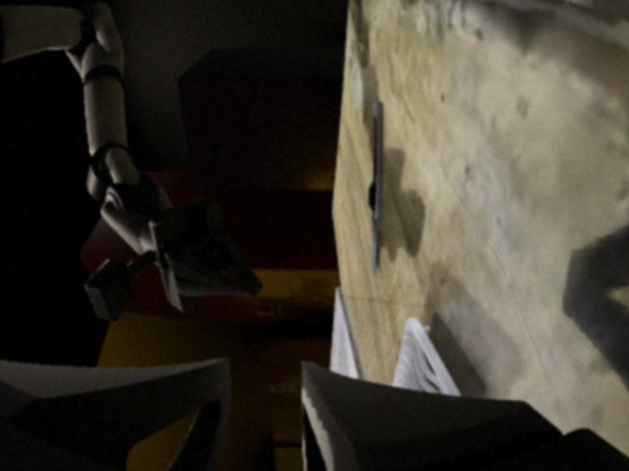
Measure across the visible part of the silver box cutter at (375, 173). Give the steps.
Actual size ≈ 18.8 cm
Endpoints: (375, 102), (375, 264)
Apparent size = 264 - 102 = 162 px
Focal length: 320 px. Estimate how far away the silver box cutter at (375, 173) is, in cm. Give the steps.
Distance from the camera = focal length * actual size / apparent size = 320 * 18.8 / 162 = 37.1 cm
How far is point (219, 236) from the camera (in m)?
0.298
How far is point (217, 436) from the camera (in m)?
0.066
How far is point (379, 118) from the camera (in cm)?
34.3
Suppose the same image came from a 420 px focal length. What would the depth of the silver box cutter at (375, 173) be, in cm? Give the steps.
Distance from the camera = focal length * actual size / apparent size = 420 * 18.8 / 162 = 48.7 cm
